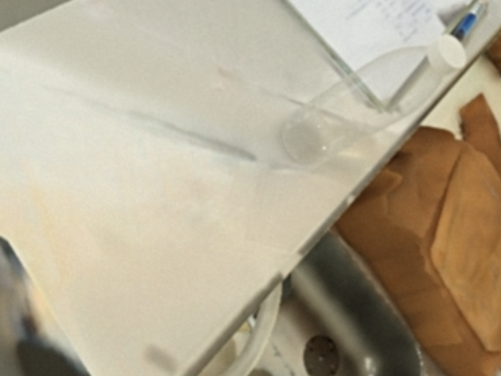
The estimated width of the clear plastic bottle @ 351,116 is 5.9cm.
